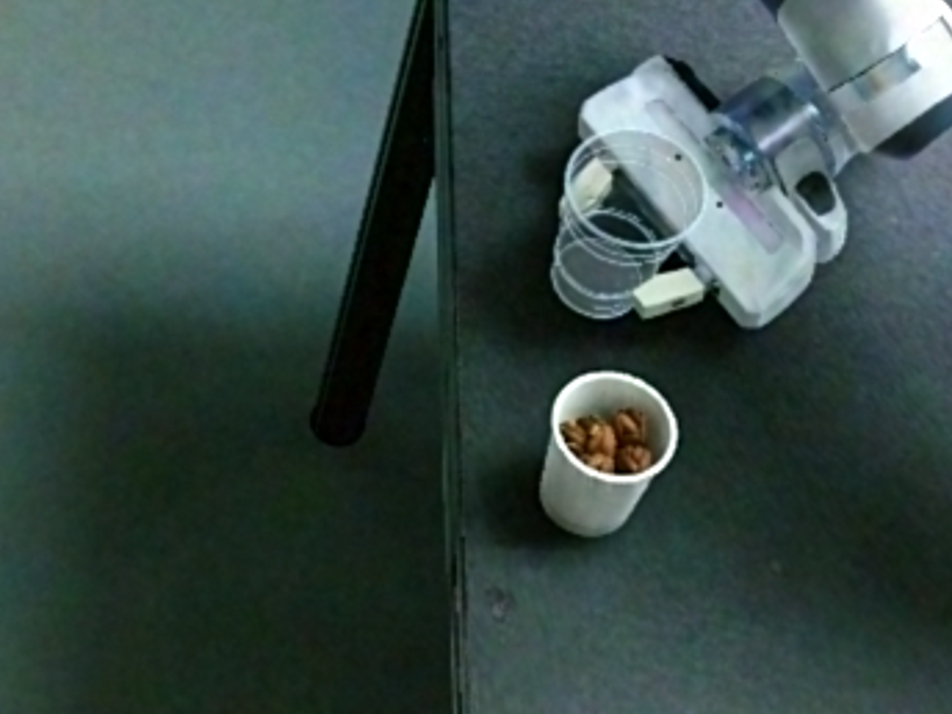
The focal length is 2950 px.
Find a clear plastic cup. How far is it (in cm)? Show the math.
Location: (671, 189)
Opposite edges: (556, 287), (673, 141)
Size in the image = √((673 − 556)² + (287 − 141)²) = 187 px
Actual size ≈ 13.5 cm
Distance = focal length × actual size ÷ size in the image = 2950 × 13.5 ÷ 187 = 213.0 cm
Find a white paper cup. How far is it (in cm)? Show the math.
Location: (579, 491)
Opposite edges: (563, 528), (637, 379)
Size in the image = √((637 − 563)² + (528 − 379)²) = 166 px
Actual size ≈ 11.5 cm
Distance = focal length × actual size ÷ size in the image = 2950 × 11.5 ÷ 166 = 204.4 cm
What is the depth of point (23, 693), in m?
2.710
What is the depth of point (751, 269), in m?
2.039
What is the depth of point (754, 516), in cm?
202.3
